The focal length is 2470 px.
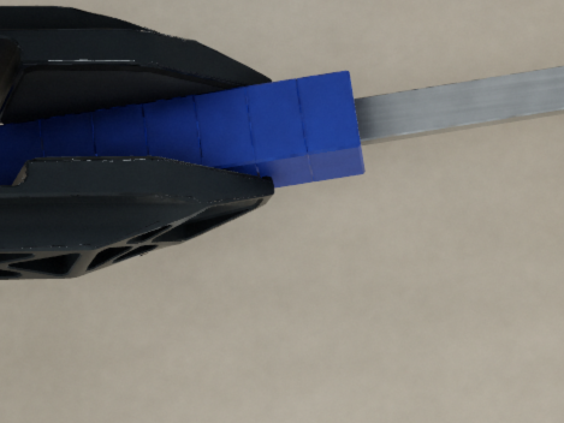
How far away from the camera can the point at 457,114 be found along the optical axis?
0.475 meters

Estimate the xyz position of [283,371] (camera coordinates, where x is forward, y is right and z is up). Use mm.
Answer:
(527, 0, -34)

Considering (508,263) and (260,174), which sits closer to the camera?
(260,174)

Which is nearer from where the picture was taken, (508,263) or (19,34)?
(19,34)

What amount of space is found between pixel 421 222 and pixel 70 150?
9.6 cm

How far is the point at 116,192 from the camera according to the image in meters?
0.451

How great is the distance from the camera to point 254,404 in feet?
1.723

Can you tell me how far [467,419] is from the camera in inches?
20.44

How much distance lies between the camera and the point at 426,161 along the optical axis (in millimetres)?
540

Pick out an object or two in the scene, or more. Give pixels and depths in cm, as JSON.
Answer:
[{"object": "fork", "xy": [260, 129], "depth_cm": 47.1}]

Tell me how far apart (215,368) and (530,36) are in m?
0.102

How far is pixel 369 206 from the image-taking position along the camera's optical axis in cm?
53.8

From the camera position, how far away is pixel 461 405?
52.0cm

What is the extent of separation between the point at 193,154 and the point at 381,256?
0.077m

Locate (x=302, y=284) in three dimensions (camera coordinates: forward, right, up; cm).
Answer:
(53.3, 0.4, -1.6)

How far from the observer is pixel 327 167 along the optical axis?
0.476m

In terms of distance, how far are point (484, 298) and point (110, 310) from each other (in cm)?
8.1
